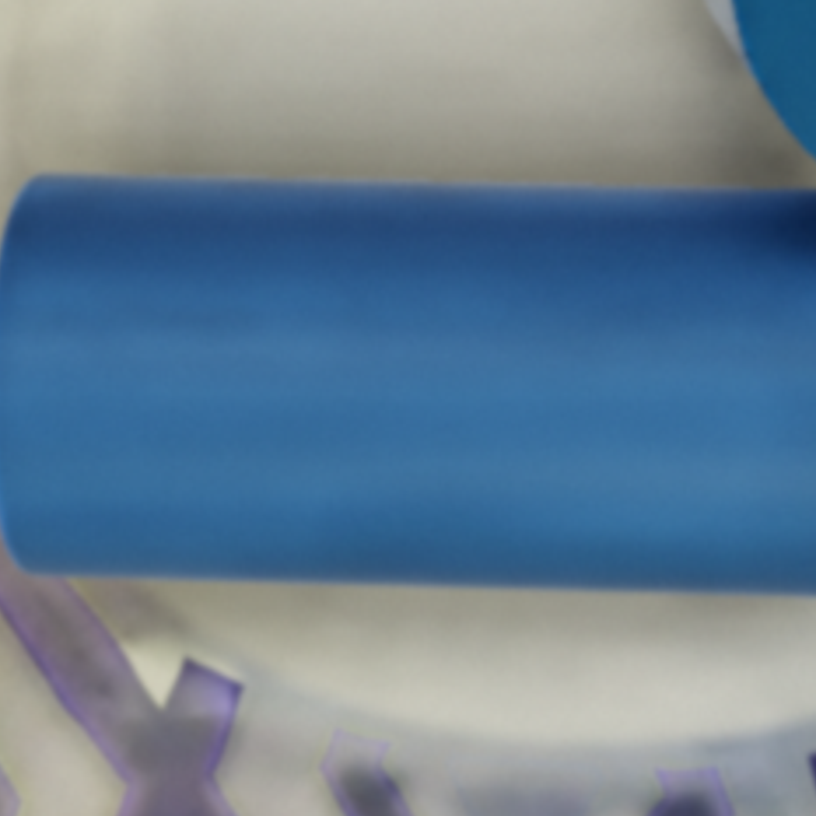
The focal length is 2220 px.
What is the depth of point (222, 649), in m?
0.18
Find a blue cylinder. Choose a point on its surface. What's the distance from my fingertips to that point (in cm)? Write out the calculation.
Where the fingertips would meet: pixel (369, 806), depth ~ 11.2 cm
Blue cylinder: pixel (169, 425), depth ~ 14.7 cm
Ahead = object depth - fingertip depth = 14.7 - 11.2 = 3.5 cm
Right of the fingertips ~ -1.4 cm
Down from the fingertips ~ -1.9 cm
Total distance = sqrt(ahead**2 + right**2 + down**2) = sqrt(3.5**2 + (-1.4)**2 + (-1.9)**2) = 4.2 cm
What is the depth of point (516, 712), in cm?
18.4
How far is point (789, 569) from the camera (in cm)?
15.2
